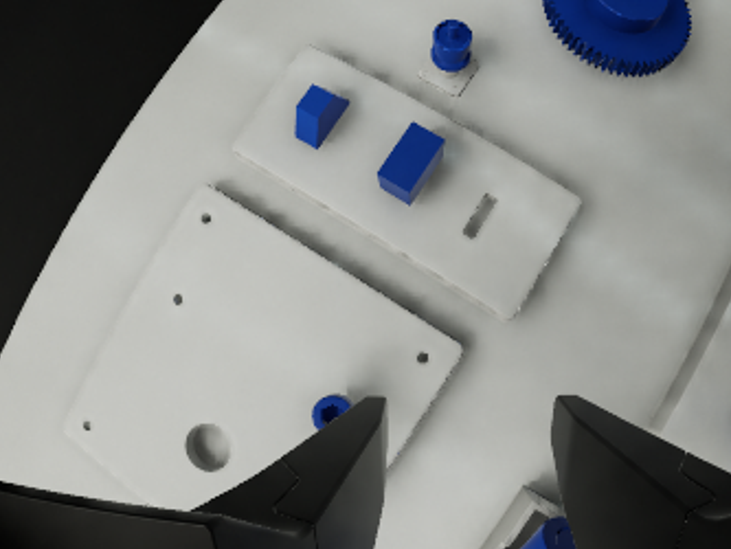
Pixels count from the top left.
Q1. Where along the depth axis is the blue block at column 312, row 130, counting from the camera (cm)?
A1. 18.4 cm from the camera.

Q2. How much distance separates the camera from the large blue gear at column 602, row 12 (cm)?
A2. Looks like 18.3 cm.

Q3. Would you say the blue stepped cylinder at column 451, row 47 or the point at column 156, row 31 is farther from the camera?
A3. I think the point at column 156, row 31.

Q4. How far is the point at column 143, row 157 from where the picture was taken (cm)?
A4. Looks like 21.0 cm.

